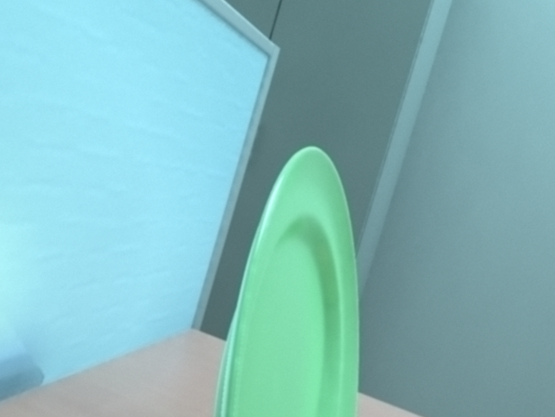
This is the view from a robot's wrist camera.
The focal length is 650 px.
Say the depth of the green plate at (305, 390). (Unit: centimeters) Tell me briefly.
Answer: Roughly 27.1 cm.
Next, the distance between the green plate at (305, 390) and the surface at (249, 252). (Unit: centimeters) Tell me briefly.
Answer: Roughly 177.8 cm.
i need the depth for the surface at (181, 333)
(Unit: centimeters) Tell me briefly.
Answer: 76.3 cm, roughly.
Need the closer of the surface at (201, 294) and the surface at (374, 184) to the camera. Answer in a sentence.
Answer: That would be the surface at (201, 294).
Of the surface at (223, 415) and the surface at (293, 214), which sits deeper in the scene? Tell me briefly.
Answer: Looks like the surface at (293, 214).
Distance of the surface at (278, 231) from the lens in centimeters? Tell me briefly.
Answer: 19.8 cm.
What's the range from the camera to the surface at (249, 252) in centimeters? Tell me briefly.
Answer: Maybe 204.5 cm.
